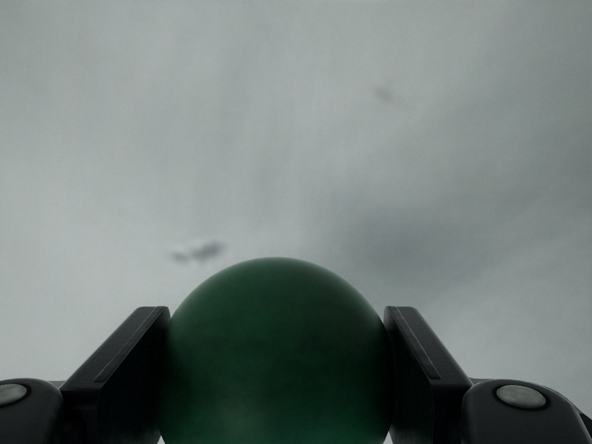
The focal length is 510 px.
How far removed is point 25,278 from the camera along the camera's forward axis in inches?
5.91

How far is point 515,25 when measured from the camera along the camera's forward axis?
0.139 metres

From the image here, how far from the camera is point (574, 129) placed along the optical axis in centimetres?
14.3

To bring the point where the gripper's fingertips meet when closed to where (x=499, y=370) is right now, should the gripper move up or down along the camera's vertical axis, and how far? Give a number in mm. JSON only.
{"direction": "down", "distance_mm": 19}

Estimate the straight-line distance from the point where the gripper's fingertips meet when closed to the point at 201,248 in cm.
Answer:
5.4

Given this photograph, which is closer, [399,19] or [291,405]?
[291,405]

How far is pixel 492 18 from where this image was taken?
0.139 meters

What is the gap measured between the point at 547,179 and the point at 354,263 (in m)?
0.059

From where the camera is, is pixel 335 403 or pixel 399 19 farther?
pixel 399 19

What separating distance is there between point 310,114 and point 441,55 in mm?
39

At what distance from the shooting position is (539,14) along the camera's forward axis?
0.454 ft

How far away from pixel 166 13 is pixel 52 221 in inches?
2.62

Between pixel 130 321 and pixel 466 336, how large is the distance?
0.338ft

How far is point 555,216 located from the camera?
14.7 cm

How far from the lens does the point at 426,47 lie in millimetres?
140

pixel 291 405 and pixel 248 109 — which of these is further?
pixel 248 109

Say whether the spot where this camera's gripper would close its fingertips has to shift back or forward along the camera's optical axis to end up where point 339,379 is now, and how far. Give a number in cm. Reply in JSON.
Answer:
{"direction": "back", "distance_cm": 2.7}

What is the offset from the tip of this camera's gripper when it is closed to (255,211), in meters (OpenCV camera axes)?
(-0.008, -0.029, 0.044)

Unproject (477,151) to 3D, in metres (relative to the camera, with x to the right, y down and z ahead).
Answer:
(0.051, -0.020, 0.144)

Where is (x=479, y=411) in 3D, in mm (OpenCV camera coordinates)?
(19, 19, 53)

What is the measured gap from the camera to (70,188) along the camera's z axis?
146 millimetres

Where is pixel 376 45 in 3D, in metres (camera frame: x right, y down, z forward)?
(0.022, -0.048, 0.140)

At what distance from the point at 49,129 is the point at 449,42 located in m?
0.113

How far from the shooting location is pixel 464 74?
0.141 m
